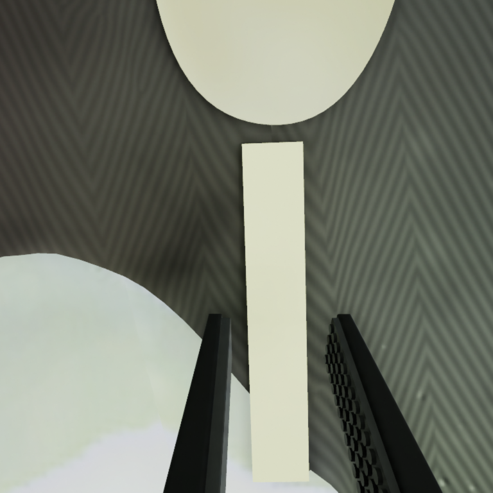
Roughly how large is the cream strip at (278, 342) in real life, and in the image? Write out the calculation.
True size ≈ 14.6 cm
Edges: (272, 142), (283, 482)
Apparent size = √((283 − 272)² + (482 − 142)²) = 340 px
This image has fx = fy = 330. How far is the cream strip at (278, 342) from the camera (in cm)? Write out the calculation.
Distance = focal length × true size / apparent size = 330 × 14.6 / 340 = 14.2 cm
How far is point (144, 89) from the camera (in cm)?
13.5
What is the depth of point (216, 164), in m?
0.137
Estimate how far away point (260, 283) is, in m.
0.138
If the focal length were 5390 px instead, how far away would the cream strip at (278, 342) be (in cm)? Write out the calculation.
Distance = focal length × true size / apparent size = 5390 × 14.6 / 340 = 231.5 cm
